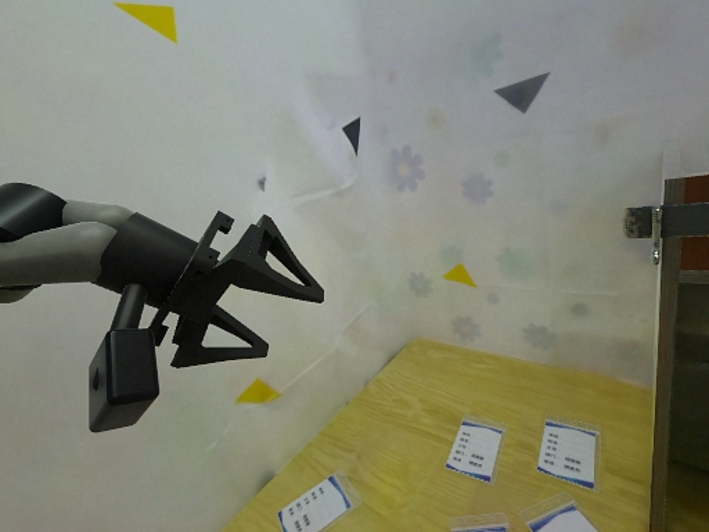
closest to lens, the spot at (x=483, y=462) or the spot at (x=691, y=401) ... the spot at (x=691, y=401)
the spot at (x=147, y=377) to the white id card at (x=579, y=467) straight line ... 0.569m
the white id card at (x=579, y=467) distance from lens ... 0.461m
